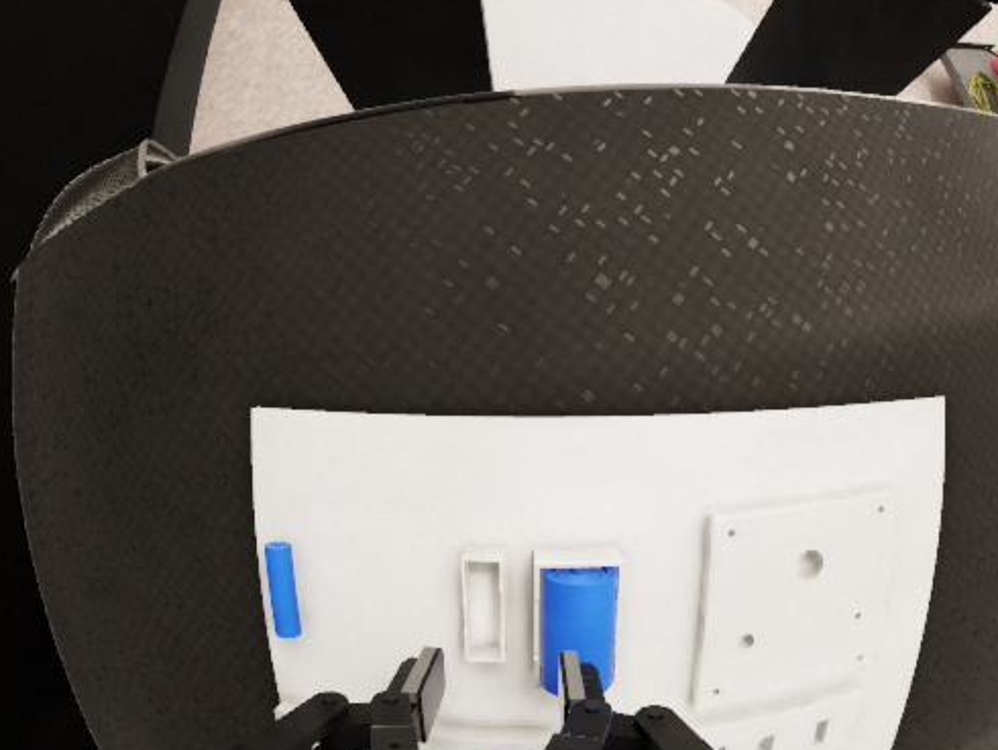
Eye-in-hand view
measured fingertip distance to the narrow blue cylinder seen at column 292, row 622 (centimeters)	12
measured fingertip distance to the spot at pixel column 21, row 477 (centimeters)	37
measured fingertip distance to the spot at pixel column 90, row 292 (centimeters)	33
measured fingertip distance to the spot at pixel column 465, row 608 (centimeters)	5
